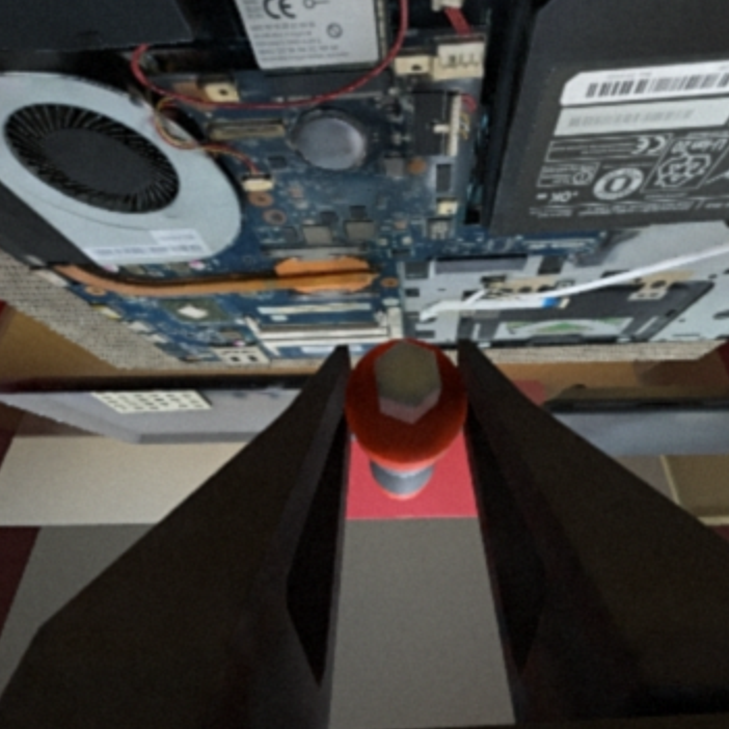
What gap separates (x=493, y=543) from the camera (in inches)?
3.77

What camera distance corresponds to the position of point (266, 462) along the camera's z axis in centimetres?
6.9

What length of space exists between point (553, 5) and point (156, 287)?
181mm

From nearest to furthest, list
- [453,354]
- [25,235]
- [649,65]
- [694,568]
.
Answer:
1. [694,568]
2. [649,65]
3. [25,235]
4. [453,354]

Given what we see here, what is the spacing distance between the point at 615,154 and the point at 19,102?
15.4cm

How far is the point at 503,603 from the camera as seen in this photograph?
0.302 ft

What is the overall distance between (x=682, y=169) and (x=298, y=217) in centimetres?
12.2

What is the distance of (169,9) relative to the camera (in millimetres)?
71

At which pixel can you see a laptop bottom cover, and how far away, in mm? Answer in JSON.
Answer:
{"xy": [214, 416], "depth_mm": 489}

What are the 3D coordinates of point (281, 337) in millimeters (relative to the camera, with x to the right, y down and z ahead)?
(-45, -22, 242)

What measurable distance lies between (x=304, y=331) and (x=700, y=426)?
1.279 feet

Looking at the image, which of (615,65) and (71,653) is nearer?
(71,653)

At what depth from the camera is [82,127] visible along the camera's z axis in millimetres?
105

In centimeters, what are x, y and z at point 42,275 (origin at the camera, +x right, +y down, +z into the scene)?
(-13.4, -4.3, 18.5)

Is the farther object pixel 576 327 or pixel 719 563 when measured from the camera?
pixel 576 327

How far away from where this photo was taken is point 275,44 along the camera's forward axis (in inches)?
3.14

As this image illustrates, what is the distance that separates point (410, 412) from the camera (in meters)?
0.087

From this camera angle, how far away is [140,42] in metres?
0.079
